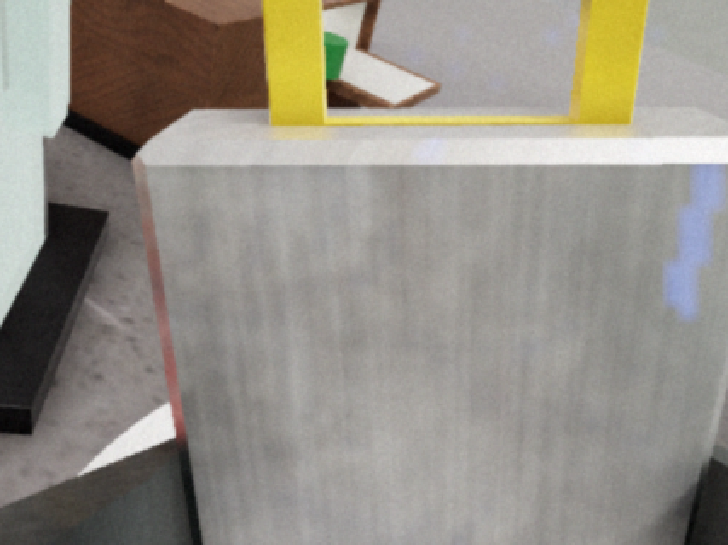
the spot at pixel <94, 131> camera distance:
0.334m
depth at the spot at pixel <84, 142>:
0.336m
the spot at pixel <109, 413> or the spot at pixel <191, 499> farther away:
the spot at pixel <109, 413>
